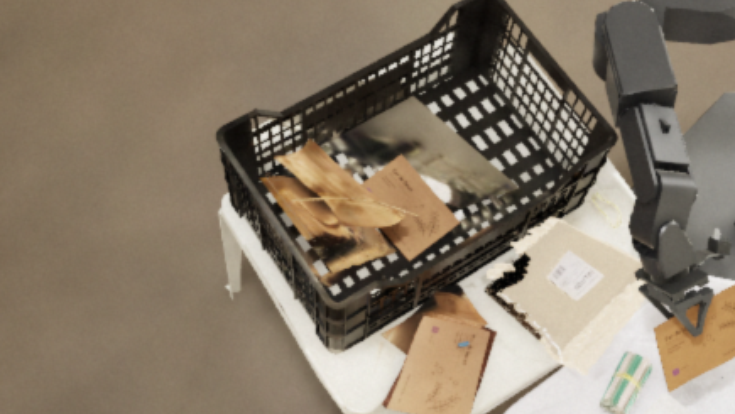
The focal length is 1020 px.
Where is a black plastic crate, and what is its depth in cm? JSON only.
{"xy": [364, 124], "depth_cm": 196.4}
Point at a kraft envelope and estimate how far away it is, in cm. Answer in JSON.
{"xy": [681, 364], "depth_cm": 158.7}
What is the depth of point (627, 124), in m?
1.507
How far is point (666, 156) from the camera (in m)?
1.462
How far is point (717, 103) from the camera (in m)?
2.528
